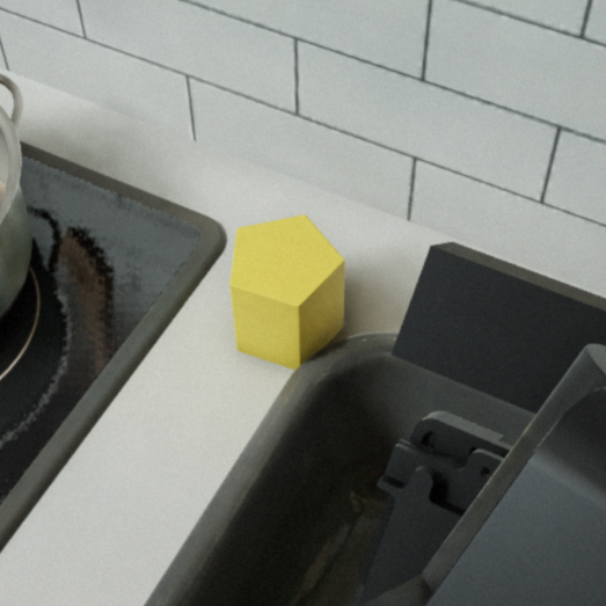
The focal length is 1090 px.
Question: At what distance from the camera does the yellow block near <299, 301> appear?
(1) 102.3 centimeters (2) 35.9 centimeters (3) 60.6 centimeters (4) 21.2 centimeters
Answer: (2)

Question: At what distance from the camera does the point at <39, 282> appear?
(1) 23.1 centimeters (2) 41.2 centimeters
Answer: (2)

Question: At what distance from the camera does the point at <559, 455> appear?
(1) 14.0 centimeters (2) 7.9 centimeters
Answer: (1)

